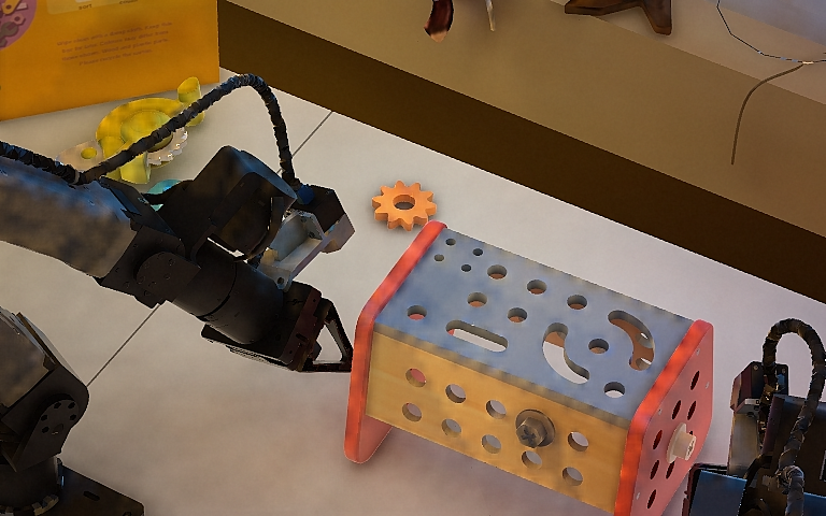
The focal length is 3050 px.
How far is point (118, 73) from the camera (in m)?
2.75
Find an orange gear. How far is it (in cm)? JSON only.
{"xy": [401, 191], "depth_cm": 266.9}
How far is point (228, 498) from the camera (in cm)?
242.6
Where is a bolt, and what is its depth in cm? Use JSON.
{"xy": [535, 424], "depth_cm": 231.8}
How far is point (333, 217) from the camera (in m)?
2.43
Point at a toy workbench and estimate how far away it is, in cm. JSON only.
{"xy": [601, 349], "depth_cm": 244.5}
